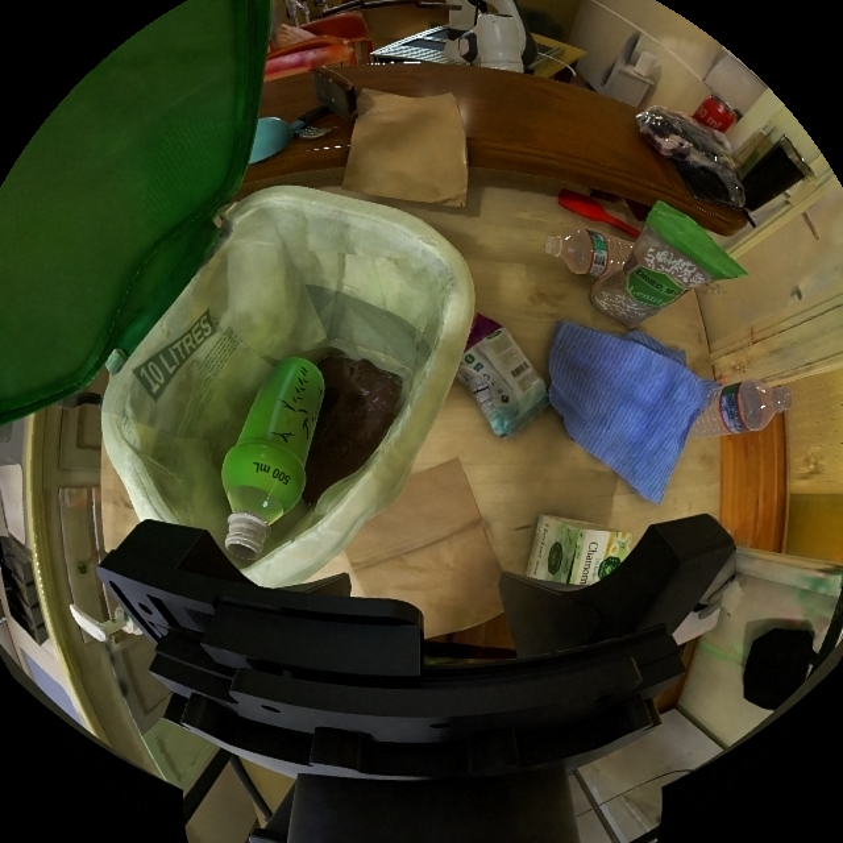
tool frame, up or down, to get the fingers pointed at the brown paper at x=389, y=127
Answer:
up
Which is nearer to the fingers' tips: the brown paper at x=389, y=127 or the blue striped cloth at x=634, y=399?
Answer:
blue striped cloth
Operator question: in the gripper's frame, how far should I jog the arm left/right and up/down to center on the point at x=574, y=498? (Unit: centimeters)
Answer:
19.5 to the right; 11.2 down
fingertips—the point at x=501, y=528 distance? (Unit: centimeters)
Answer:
25.4
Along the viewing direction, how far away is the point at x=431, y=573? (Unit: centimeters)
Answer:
37.0
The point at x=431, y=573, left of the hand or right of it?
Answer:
right
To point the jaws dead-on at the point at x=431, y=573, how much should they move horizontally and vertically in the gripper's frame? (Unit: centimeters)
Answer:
1.1 to the right; 18.3 down
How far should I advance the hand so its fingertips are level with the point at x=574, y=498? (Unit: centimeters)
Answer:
20.7
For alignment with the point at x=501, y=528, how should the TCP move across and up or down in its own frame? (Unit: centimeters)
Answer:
9.6 to the right; 13.9 down
